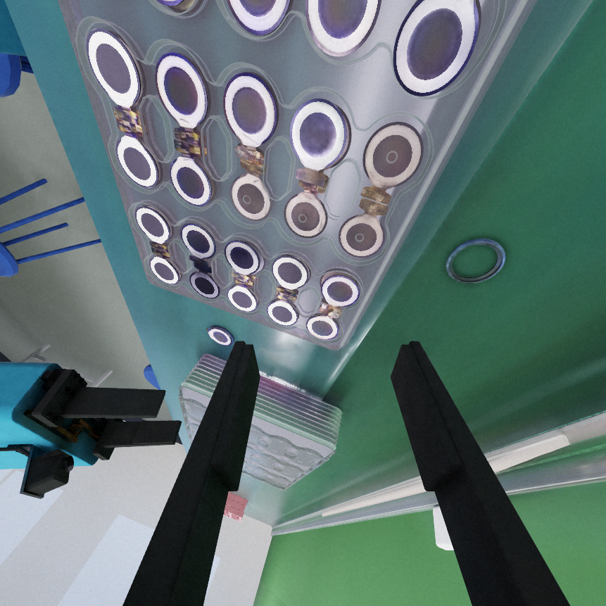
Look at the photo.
Q: What's the minimum gripper opening that fits around the white rimmed disc @ <320, 136> in inches?
A: 1.7 inches, roughly.
Q: Which of the white rimmed disc @ <320, 136> and the clear plastic tray @ <248, 196> is the camera farther from?
A: The clear plastic tray is the more distant one.
Q: how far between the white rimmed disc @ <320, 136> and the clear plastic tray @ <248, 196>
Give it in inches.
A: It's about 3.4 inches.
